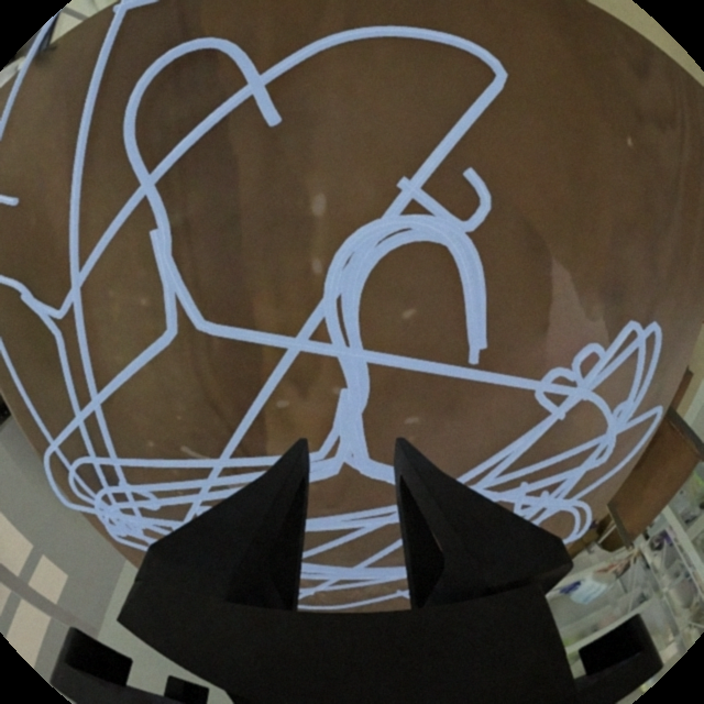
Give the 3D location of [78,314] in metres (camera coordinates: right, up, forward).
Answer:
(-0.137, 0.019, 0.112)

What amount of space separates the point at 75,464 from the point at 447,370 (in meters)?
0.264

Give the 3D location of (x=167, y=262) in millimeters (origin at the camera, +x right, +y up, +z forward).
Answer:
(-67, 33, 96)

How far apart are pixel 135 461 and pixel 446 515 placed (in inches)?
7.36

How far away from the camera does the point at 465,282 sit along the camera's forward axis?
106 millimetres

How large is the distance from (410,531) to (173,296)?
119mm

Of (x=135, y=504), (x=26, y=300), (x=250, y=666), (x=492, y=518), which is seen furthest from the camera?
(x=135, y=504)

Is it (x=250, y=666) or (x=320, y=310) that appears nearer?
(x=250, y=666)

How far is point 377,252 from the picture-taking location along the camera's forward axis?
109 millimetres

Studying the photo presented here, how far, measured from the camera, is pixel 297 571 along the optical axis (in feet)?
0.267

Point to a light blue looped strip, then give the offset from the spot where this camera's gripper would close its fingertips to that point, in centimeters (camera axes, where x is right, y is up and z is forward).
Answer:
[414,186], offset (2.2, 9.7, -1.7)

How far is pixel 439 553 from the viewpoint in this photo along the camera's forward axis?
0.083m

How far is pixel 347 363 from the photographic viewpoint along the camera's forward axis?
0.387 feet

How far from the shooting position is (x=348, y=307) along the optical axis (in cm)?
11.3

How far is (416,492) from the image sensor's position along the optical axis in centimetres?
8.0

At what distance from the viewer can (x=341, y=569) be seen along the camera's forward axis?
198 millimetres

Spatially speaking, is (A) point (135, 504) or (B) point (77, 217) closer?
(B) point (77, 217)

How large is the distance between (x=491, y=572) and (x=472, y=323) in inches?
3.58
